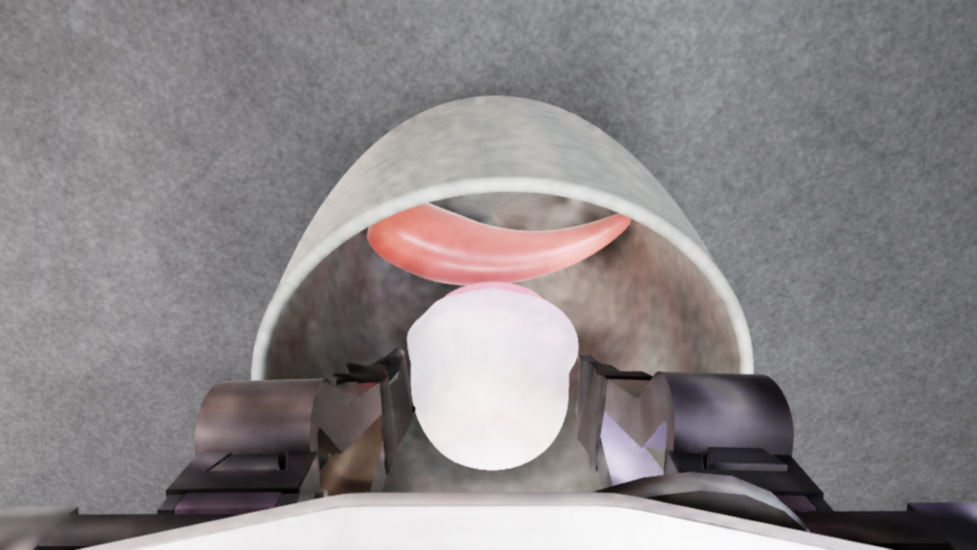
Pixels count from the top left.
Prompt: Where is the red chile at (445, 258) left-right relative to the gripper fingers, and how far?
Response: Should be 1.3 cm to the left.

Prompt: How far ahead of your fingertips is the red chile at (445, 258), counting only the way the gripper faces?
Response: About 2.0 cm.

